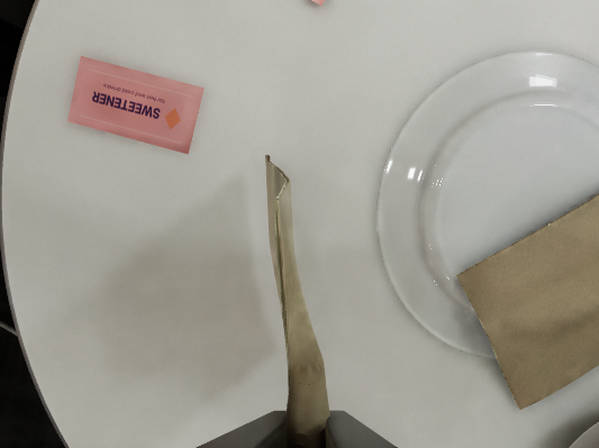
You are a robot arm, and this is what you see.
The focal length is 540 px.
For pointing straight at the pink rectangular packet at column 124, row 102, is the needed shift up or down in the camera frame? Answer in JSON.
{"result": "up"}
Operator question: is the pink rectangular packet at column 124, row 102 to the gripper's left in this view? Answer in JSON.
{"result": true}
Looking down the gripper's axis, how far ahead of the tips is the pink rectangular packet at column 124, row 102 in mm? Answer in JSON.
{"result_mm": 174}
